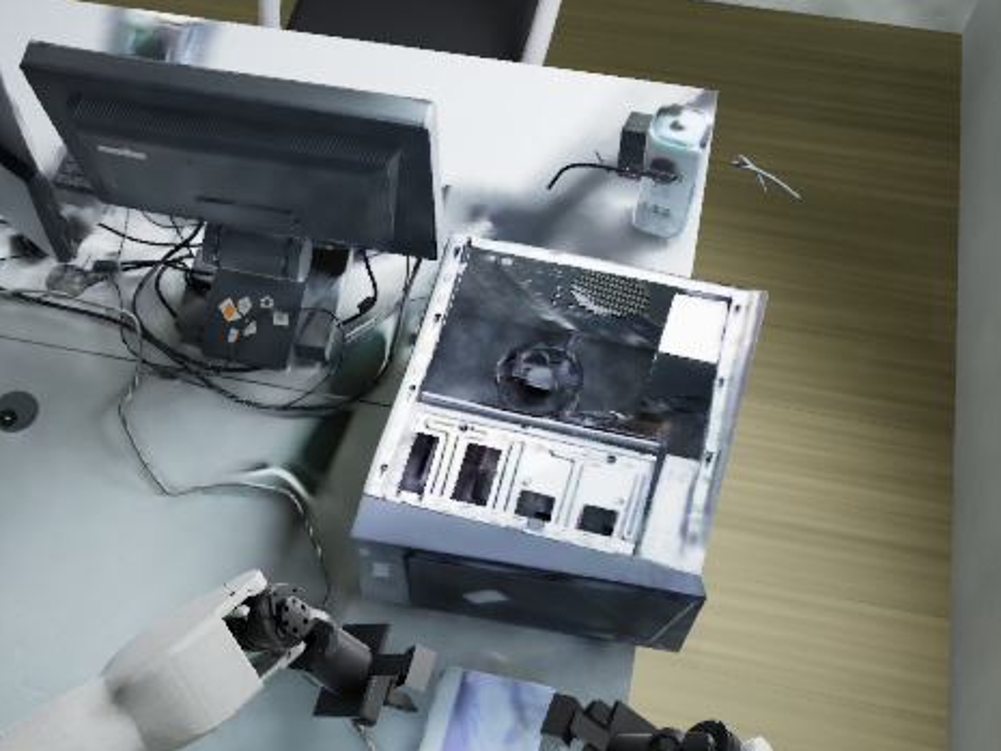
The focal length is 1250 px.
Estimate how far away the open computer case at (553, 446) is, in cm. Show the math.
Real size ≈ 42.8 cm
Edges: (517, 625), (591, 258)
Size in pixels = sqrt((591 - 517)^2 + (625 - 258)^2) = 374 px
Distance from the camera = focal length * real size / size in pixels = 1250 * 42.8 / 374 = 143.0 cm
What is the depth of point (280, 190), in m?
1.352
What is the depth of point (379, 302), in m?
1.590
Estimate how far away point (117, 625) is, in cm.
139.8
